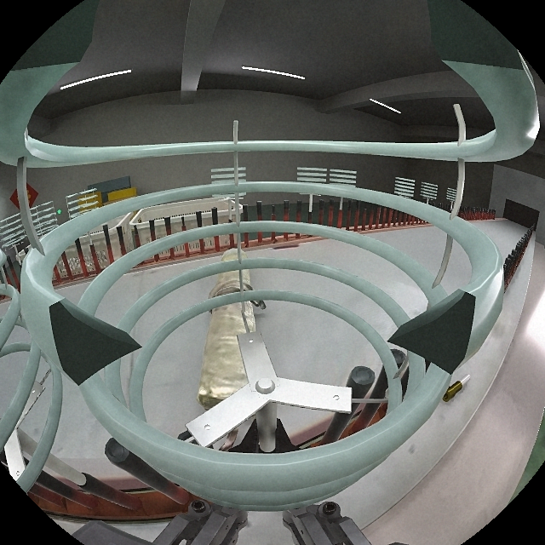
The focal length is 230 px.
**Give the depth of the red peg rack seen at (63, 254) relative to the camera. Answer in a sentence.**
It's about 51.0 centimetres away.

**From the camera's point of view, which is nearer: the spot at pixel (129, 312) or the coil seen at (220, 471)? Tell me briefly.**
The coil seen at (220, 471), by the look of it.

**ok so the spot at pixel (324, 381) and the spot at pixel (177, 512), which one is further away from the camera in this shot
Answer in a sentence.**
It's the spot at pixel (324, 381).

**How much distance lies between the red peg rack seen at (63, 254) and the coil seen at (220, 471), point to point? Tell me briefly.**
Estimated: 82.8 centimetres.

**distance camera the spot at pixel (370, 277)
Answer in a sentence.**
That's 60.0 centimetres.

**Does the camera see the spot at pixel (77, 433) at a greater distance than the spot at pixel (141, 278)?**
No.

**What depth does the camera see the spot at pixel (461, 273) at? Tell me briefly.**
Estimated at 61.7 centimetres.

